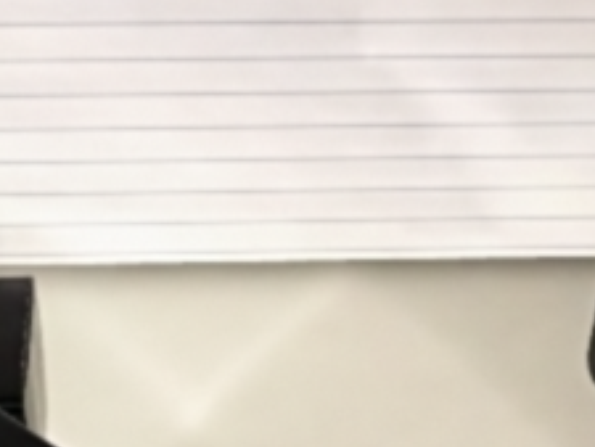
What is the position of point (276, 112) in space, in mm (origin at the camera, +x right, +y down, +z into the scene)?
(-6, -28, 271)

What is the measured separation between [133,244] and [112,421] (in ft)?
0.201

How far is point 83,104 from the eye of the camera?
261mm

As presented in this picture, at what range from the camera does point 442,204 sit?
11.42 inches

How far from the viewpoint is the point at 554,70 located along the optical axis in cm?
28.0

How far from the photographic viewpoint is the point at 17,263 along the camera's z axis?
27.5cm

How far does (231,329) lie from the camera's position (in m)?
0.301

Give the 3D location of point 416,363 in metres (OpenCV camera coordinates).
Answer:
(0.034, 0.042, 0.317)

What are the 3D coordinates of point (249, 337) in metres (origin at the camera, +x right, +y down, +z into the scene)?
(-0.014, 0.033, 0.303)

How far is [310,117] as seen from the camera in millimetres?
274

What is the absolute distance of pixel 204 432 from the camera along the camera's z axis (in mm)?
313

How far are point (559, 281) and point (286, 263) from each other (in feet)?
0.257

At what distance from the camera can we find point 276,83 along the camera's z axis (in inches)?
10.57

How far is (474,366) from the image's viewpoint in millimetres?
320
